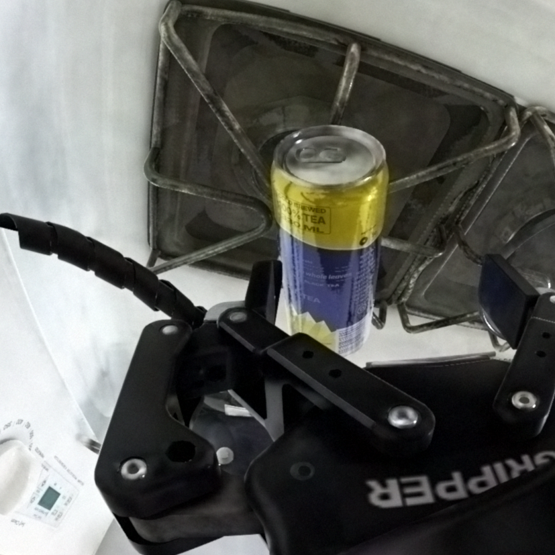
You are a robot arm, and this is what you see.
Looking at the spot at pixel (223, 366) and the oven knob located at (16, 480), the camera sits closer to the spot at pixel (223, 366).
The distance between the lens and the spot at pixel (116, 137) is 0.271 m.
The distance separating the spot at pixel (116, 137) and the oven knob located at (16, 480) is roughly 0.234 m.
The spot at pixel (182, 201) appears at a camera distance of 0.316 m.
